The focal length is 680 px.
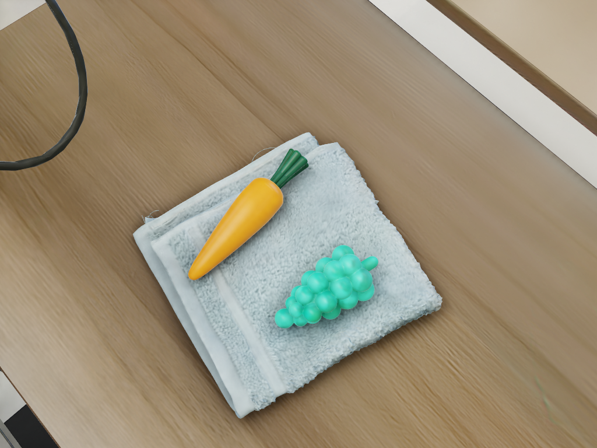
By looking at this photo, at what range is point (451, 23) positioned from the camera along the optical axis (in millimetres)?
1541

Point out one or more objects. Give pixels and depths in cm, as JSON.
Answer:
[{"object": "orange toy carrot", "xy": [261, 211], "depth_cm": 51.4}, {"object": "green toy grapes", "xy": [332, 283], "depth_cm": 48.1}]

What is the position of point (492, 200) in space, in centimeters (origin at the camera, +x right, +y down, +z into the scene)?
(16.2, -1.9, 57.1)

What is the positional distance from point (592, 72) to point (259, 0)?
321 mm

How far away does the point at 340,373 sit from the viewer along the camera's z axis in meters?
0.509

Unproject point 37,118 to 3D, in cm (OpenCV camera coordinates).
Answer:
(-22.7, -9.2, 59.5)

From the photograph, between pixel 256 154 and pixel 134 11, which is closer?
pixel 256 154

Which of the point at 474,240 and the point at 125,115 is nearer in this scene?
the point at 474,240

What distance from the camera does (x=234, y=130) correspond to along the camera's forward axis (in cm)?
59.4

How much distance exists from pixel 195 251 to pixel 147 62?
20.0 centimetres

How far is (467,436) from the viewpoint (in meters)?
0.492

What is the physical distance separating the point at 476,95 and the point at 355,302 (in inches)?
9.67

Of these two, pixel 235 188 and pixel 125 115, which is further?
pixel 125 115

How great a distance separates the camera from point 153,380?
504mm

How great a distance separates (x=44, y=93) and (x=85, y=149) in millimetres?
72

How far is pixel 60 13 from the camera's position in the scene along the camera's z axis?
1.203 feet

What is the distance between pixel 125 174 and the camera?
574 mm

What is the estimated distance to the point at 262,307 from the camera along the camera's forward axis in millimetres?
503
